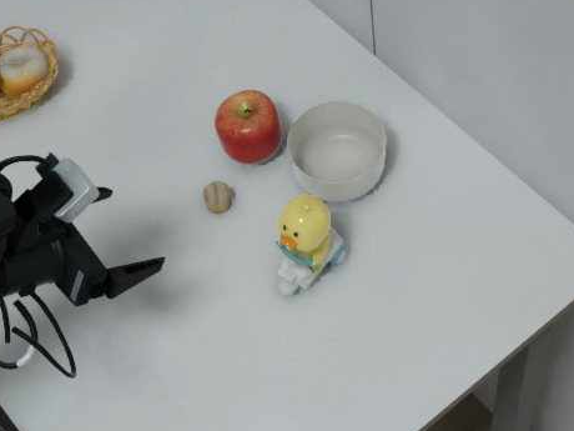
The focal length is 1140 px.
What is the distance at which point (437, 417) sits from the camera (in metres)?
1.159

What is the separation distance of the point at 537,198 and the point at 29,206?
57.8 cm

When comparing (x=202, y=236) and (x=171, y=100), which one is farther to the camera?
(x=171, y=100)

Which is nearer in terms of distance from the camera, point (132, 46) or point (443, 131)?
point (443, 131)

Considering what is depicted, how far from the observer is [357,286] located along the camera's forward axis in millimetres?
1235

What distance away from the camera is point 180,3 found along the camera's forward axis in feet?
4.835

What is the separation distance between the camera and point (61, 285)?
3.452 feet

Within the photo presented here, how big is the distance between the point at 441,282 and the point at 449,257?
0.105 feet

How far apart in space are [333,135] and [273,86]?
4.29 inches

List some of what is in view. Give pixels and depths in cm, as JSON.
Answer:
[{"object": "bowl", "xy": [331, 143], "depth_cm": 133.2}, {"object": "red apple", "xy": [248, 130], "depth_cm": 127.1}, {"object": "yellow duck toy", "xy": [307, 242], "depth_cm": 116.1}, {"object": "small wooden disc", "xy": [212, 191], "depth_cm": 129.2}]

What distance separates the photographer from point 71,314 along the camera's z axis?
4.113 ft

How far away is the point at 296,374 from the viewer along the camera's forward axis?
118.9cm

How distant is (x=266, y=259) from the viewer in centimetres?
126.4

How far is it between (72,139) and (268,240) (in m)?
0.288

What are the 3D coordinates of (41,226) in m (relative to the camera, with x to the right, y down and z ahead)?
(-0.221, 0.010, 1.017)

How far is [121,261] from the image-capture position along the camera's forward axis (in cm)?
128.2

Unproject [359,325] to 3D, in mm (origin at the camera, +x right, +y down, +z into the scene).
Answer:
(78, 117, 1211)

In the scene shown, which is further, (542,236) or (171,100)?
(171,100)
